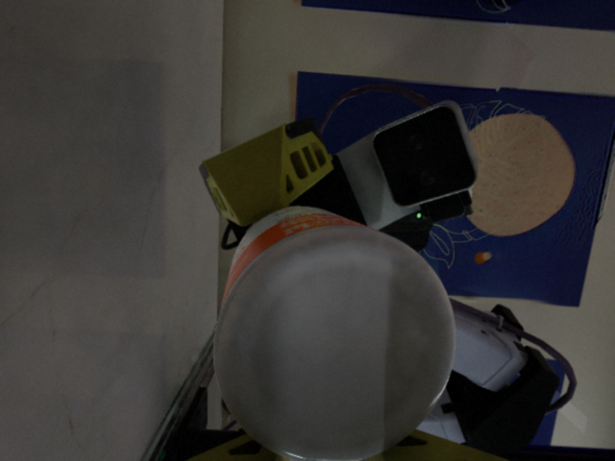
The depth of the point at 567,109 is 694 millimetres.
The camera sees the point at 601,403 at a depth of 806 millimetres.
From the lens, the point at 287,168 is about 130 millimetres away.
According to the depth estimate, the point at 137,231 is 343 millimetres from the camera.
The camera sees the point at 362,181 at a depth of 213 millimetres.
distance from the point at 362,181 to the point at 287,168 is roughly 92 millimetres
